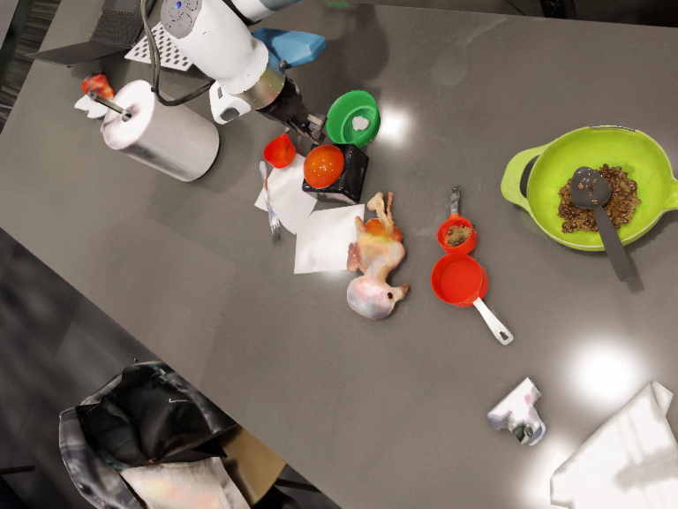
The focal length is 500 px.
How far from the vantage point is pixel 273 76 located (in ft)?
2.372

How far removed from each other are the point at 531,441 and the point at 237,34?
27.33 inches

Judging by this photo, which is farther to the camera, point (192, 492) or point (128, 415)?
point (128, 415)

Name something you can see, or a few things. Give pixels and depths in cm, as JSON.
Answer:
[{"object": "laptop", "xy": [124, 20], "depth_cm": 166.0}, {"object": "small green bowl", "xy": [365, 106], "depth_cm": 107.0}, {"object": "red measuring cup", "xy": [463, 269], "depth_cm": 87.6}, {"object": "lime green mixing bowl", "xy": [541, 193], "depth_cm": 80.4}, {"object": "toy", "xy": [372, 290], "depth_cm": 88.8}]

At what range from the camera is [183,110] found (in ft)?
3.887

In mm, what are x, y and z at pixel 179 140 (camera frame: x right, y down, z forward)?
(-373, -267, 1171)

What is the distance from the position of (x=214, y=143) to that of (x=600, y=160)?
0.873 metres

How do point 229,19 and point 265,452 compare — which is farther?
point 265,452

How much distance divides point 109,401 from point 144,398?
0.076 metres

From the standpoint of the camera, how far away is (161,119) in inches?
44.11

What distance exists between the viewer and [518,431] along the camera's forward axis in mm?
743

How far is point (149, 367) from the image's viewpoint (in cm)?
124.8

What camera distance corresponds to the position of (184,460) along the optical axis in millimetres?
1145

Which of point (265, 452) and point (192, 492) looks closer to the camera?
point (192, 492)

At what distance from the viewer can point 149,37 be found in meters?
0.647

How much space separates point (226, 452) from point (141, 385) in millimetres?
278

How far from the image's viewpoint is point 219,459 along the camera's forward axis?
114.6cm

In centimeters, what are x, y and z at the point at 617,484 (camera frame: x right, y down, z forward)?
(38.3, 31.6, 68.8)
